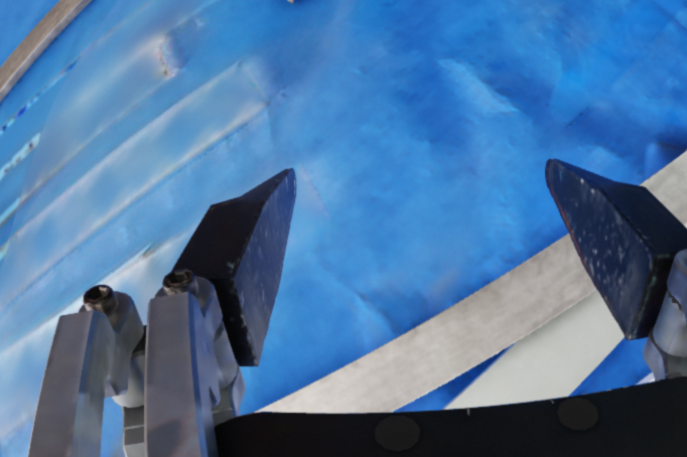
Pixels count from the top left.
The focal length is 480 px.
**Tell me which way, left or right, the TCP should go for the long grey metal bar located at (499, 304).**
Right.

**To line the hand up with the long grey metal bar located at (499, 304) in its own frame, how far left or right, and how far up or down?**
5.4 centimetres right and 12.6 centimetres down.

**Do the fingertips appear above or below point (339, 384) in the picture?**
Above.

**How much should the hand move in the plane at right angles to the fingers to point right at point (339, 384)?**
4.0 centimetres left and 17.0 centimetres down.

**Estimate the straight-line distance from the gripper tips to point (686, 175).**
About 22.6 centimetres.

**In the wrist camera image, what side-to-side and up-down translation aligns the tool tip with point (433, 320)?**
1.6 centimetres right and 13.6 centimetres down.

